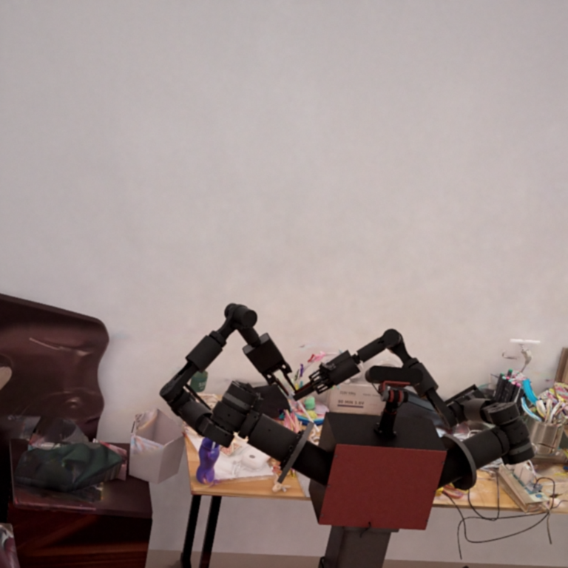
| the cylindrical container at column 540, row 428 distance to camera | 4.56 m |
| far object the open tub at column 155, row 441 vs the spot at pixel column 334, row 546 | the open tub at column 155, row 441 |
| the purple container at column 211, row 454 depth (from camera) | 4.07 m |
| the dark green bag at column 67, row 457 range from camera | 4.32 m |
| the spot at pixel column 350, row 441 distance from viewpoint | 3.45 m |
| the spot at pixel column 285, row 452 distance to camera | 3.49 m |
